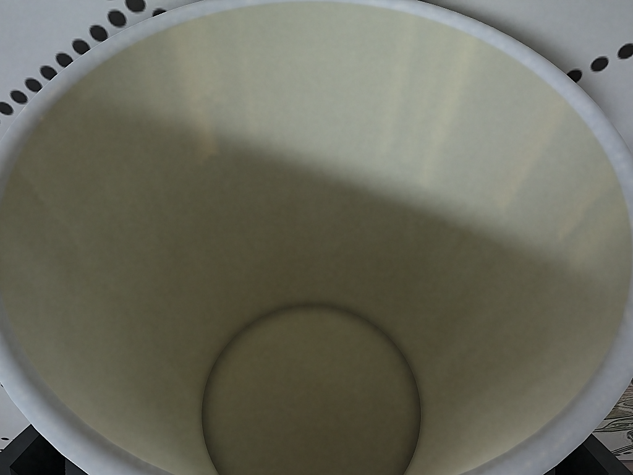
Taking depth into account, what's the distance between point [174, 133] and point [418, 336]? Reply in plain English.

Measured point to point, point [174, 133] and point [418, 336] are 0.073 m apart.

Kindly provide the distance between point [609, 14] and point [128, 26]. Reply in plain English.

The distance of point [609, 14] from point [128, 26] is about 0.087 m.

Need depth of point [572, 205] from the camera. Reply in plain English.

The camera sees point [572, 205] at a depth of 0.068 m.

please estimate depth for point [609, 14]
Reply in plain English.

The z-distance from the camera to point [609, 14] is 0.095 m.

